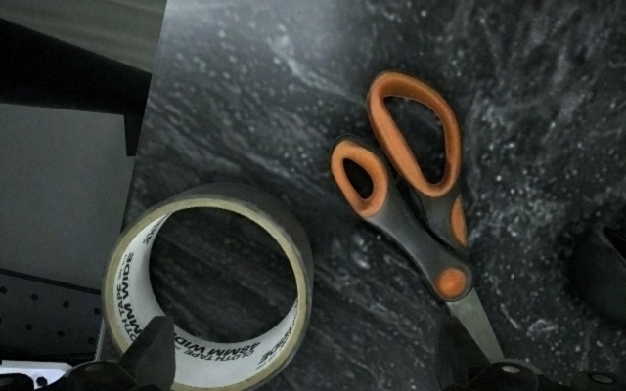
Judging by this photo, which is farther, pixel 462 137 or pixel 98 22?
pixel 98 22

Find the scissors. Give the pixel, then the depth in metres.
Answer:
(462, 301), 0.257 metres

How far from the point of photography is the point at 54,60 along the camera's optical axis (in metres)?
0.23

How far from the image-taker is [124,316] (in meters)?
0.23

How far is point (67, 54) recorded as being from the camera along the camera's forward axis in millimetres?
243

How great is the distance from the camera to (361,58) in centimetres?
25.1

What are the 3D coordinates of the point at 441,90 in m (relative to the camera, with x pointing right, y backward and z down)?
(0.062, -0.253, -0.050)

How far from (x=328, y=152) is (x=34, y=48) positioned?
0.437ft

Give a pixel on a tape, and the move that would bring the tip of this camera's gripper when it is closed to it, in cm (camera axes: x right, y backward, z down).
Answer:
[139, 303], offset (-7.8, -6.3, 0.2)

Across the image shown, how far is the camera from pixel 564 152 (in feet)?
0.84

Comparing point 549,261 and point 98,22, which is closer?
point 549,261

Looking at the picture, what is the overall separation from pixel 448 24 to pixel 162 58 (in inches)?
5.37

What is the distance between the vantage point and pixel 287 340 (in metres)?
0.22

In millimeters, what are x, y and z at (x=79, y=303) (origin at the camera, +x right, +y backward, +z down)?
(-186, -421, 86)

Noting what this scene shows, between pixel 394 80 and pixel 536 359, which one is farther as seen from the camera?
pixel 536 359

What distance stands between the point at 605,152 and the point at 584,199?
0.082 feet

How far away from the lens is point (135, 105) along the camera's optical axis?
1.125 feet

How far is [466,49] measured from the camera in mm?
251

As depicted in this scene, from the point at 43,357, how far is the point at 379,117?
34.4 centimetres
